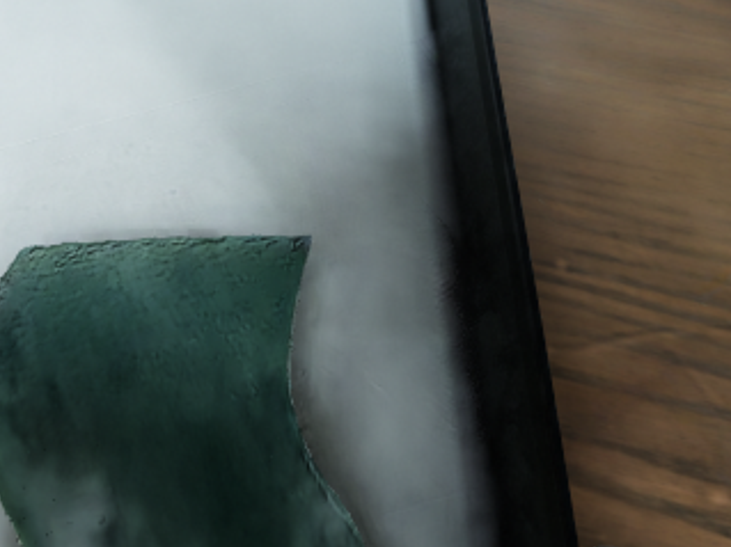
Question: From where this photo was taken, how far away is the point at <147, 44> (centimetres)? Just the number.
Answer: 19

